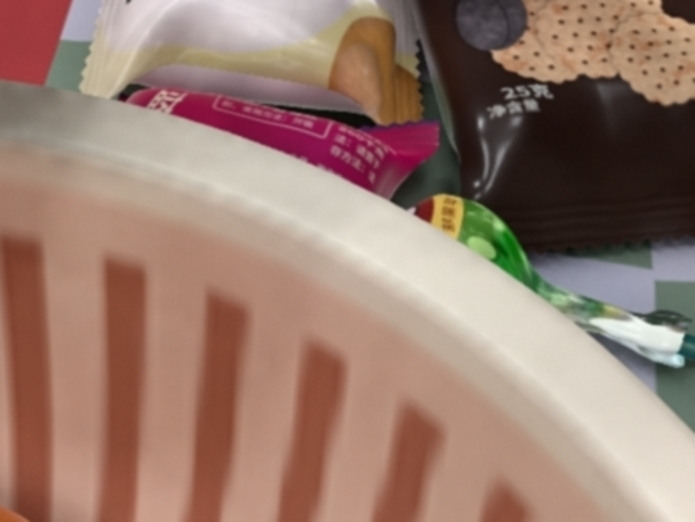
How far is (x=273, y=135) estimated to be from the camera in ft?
0.778

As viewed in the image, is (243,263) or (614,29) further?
(614,29)

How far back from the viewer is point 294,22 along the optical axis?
265 millimetres

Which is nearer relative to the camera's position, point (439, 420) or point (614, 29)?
point (439, 420)

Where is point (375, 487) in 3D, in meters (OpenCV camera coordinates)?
(0.003, 0.024, 0.163)

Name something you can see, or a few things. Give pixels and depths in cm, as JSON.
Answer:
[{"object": "green lollipop", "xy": [477, 220], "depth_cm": 23.7}]

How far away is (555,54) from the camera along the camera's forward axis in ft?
0.876

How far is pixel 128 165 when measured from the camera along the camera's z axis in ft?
0.507

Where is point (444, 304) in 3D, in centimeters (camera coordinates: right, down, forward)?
(0.9, 0.4, 14.4)

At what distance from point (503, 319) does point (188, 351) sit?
0.132 feet

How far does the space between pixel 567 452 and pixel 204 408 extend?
0.049 m

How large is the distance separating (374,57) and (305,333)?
12.0 cm

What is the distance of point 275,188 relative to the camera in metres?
0.152

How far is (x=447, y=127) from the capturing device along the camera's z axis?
0.271 m

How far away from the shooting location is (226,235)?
6.09 inches

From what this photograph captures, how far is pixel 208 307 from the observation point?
0.532 feet

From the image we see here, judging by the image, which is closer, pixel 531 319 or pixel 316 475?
pixel 531 319

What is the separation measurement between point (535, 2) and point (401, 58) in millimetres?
26
